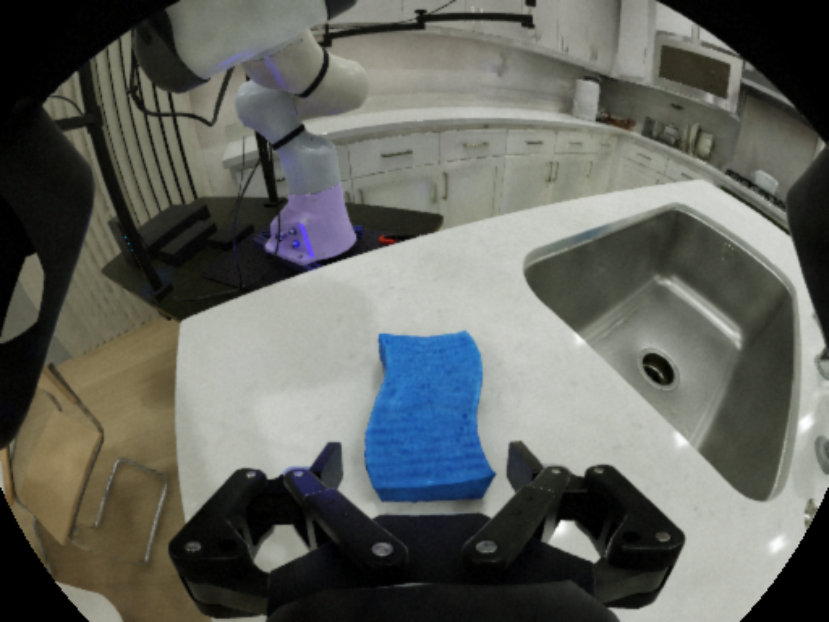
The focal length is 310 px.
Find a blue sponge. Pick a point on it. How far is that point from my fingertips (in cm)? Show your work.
Where the fingertips would meet: pixel (424, 451), depth ~ 15.9 cm
Blue sponge: pixel (439, 413), depth ~ 17.6 cm
Forward = object depth - fingertip depth = 17.6 - 15.9 = 1.7 cm
Right of the fingertips ~ 0.9 cm
Down from the fingertips ~ -1.7 cm
Distance = sqrt(forward**2 + right**2 + down**2) = sqrt(1.7**2 + 0.9**2 + (-1.7)**2) = 2.6 cm
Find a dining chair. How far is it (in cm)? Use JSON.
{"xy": [91, 444], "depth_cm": 54.1}
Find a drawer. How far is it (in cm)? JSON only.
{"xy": [459, 146], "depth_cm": 147.2}
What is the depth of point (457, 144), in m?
1.461
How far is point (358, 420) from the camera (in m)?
0.201
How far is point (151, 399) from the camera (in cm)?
119.0
